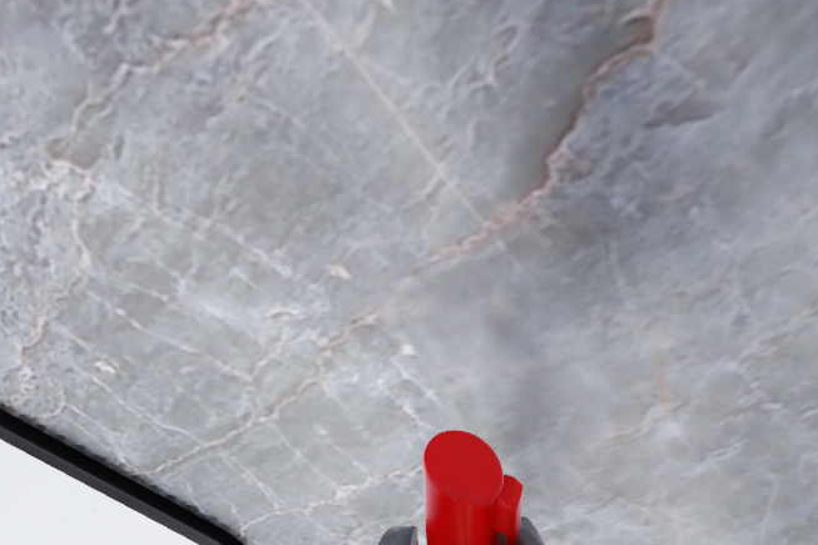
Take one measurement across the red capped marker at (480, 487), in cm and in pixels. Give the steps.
True size ≈ 1.4 cm
Endpoints: (423, 487), (523, 487)
Size in the image = 523 − 423 = 100 px
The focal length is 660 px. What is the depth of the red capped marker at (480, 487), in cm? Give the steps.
Depth = focal length × true size ÷ size in the image = 660 × 1.4 ÷ 100 = 9.2 cm
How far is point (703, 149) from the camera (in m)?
0.116
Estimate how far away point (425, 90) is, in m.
0.118
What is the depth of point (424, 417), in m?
0.159
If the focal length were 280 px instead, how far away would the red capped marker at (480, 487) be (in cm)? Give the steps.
Depth = focal length × true size ÷ size in the image = 280 × 1.4 ÷ 100 = 3.9 cm
